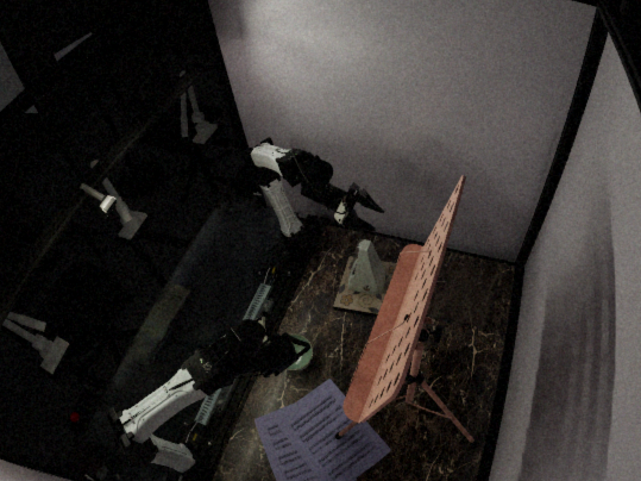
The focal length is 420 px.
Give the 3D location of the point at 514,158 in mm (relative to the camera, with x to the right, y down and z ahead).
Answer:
(546, -237, 1096)

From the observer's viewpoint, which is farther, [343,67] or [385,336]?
[343,67]

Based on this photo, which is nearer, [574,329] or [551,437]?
[551,437]

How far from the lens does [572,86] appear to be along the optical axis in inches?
33.56

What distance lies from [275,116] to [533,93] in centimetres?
77.0

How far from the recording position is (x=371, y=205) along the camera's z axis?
1015 mm

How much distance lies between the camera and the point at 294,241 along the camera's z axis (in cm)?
136.6

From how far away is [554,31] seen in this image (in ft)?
2.528

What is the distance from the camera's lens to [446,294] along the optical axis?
1334mm

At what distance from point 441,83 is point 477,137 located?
19.2 centimetres

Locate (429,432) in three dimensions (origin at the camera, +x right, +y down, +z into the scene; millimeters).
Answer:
(299, 537, 1066)

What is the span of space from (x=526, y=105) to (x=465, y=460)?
0.964 metres

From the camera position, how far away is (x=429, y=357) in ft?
3.963

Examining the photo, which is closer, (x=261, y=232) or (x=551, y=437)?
(x=551, y=437)

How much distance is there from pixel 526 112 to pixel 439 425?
0.886 metres

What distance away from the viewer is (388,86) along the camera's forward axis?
42.21 inches

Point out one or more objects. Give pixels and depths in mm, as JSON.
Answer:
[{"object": "sheet music paper", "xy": [325, 451], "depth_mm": 1073}, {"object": "pink music stand", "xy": [406, 287], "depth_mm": 831}, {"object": "white metronome", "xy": [364, 279], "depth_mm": 1309}]

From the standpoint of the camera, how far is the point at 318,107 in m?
1.214
